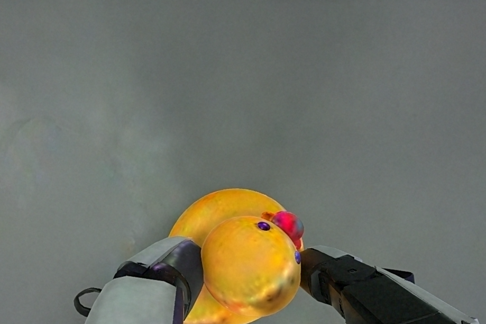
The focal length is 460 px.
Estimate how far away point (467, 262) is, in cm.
28.6
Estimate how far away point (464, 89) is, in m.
0.26
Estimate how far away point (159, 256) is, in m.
0.17
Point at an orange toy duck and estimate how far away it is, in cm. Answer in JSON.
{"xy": [231, 258], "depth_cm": 17.9}
